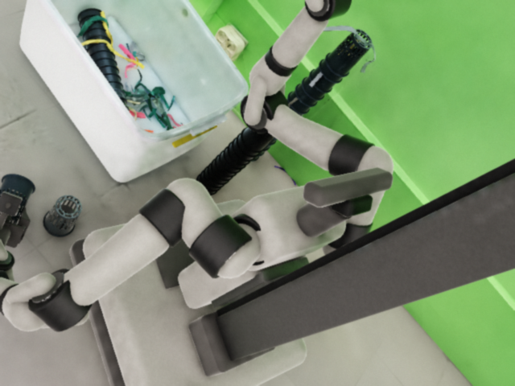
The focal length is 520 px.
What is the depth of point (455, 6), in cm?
128.0
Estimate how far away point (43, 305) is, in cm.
82.8
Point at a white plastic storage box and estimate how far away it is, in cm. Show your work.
Location: (193, 47)
Edge pixels: (63, 107), (197, 12)
Size in pixels = √((197 − 63)² + (107 − 12)²) = 164 px
Real size ≈ 46.1 cm
Distance from the camera = focal length × real size / size in pixels = 520 × 46.1 / 164 = 146.2 cm
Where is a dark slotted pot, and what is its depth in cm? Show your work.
Location: (46, 222)
Edge pixels: (52, 207), (74, 225)
Size in pixels = √((74 − 52)² + (225 − 207)²) = 28 px
Real size ≈ 7.4 cm
Distance from the camera = focal length × real size / size in pixels = 520 × 7.4 / 28 = 137.4 cm
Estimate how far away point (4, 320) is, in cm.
120.7
